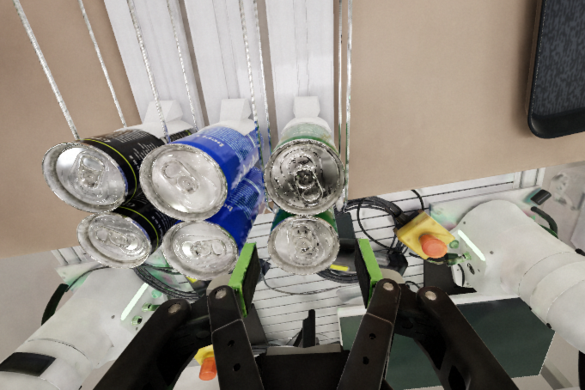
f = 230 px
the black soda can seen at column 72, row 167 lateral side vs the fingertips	left
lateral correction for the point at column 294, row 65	left
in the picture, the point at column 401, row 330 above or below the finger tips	below
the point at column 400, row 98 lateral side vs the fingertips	right
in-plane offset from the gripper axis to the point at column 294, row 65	1.3 cm to the left, 12.8 cm up
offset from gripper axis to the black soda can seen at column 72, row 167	15.9 cm to the left, 5.6 cm up
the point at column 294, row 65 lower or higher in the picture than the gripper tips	higher
